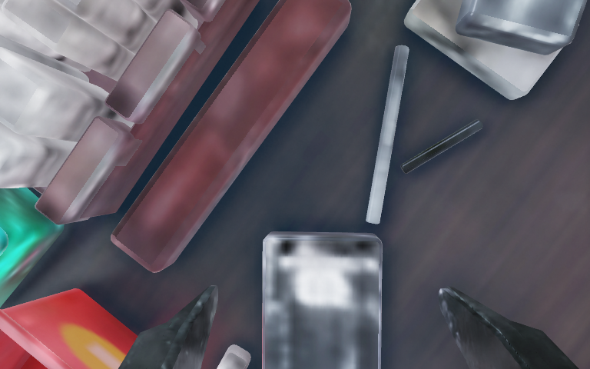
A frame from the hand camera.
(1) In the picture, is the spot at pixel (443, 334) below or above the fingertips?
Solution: The spot at pixel (443, 334) appears below the fingertips in the picture.
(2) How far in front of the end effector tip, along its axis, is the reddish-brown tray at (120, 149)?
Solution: The gripper's remaining advance to be level with the reddish-brown tray at (120, 149) is 3.4 centimeters.
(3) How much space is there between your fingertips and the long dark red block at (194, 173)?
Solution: Distance from the claw tips to the long dark red block at (194, 173) is estimated at 7.6 centimeters.
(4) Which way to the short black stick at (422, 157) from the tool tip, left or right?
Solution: Relative to the gripper, the short black stick at (422, 157) is on the right.
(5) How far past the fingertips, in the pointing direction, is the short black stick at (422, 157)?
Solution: Projected onto the approach axis, the distance from the fingertips to the short black stick at (422, 157) comes to 5.5 centimeters.
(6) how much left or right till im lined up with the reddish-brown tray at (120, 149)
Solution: To be in line with the reddish-brown tray at (120, 149), the fingertips should slide 8.3 centimeters to the left.
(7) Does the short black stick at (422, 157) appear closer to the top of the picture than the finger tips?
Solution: Yes.
